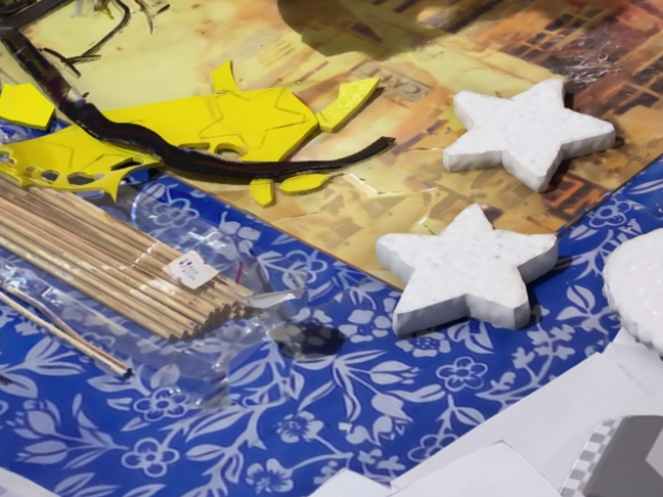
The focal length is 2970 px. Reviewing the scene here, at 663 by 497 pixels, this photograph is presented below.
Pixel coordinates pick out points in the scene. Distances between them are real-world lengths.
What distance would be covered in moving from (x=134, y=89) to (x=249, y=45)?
0.064 meters

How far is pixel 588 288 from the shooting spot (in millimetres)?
1281

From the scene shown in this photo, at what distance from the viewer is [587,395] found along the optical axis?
1.224 metres

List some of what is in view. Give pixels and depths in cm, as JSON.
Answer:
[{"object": "long black strip", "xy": [30, 57], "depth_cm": 143.7}, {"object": "small yellow foam scrap", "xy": [352, 98], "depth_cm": 140.1}, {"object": "white foam star", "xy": [467, 276], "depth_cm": 127.3}]

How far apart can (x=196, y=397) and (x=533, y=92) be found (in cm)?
24.8

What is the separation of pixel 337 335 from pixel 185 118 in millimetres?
176

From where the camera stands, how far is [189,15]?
4.840ft

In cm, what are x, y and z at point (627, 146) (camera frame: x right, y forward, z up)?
(13.6, 136.3, 4.7)

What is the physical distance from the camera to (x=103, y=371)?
1260mm

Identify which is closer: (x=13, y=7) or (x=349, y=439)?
(x=349, y=439)

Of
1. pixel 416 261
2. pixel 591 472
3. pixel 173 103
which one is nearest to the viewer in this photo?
pixel 591 472

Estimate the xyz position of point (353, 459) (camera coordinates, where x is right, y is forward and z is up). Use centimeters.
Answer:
(0.9, 120.5, -8.6)

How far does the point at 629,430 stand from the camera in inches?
47.51

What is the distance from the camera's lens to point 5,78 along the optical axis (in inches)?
56.73

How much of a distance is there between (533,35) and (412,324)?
0.235 m

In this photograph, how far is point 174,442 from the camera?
4.007 ft

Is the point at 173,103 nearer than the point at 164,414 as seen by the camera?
No

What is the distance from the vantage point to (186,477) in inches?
47.40
